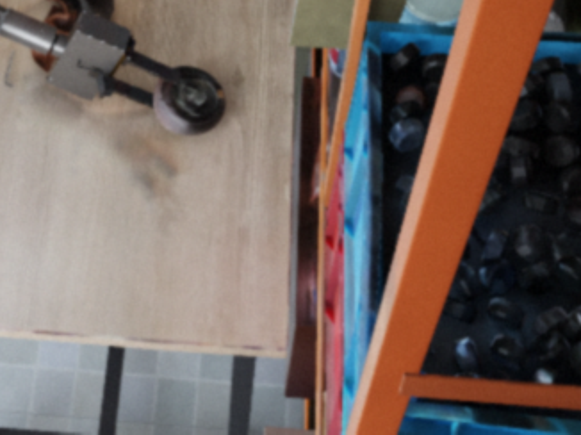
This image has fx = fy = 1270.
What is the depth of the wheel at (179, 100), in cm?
207.0
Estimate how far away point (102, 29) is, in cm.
196.2
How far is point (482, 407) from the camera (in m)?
1.297
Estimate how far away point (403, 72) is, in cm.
155.4
